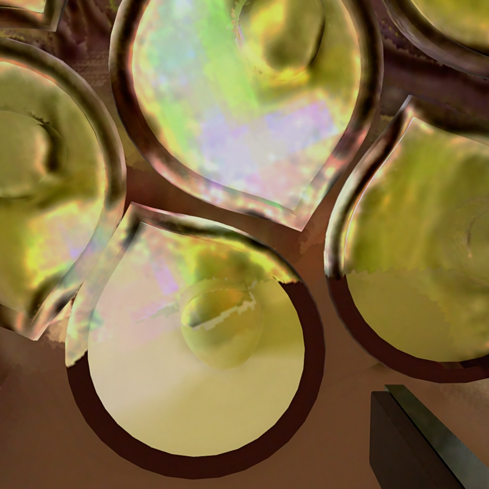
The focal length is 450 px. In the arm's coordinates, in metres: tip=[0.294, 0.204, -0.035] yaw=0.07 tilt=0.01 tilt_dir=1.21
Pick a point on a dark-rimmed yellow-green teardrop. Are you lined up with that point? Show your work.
Dark-rimmed yellow-green teardrop: pixel (170, 348)
Spot straight below the gripper: (197, 365)
Offset right in the picture ≈ -0.008 m
Offset up in the picture ≈ 0.005 m
Picture right, in the arm's axes = (cos(yaw), sin(yaw)) = (cos(0.07), sin(0.07)) = (0.998, 0.070)
Picture up, in the arm's axes = (-sin(yaw), cos(yaw)) = (-0.070, 0.998)
Move = offset right × picture right + offset up × picture up = -0.008 × (0.998, 0.070) + 0.005 × (-0.070, 0.998) = (-0.008, 0.004) m
New position = tip + move = (0.294, 0.204) + (-0.008, 0.004) = (0.286, 0.208) m
Length of the move = √((-0.008)² + 0.004²) = 0.009 m
Lined up (within 0.02 m)? 0.009 < 0.02, so yes
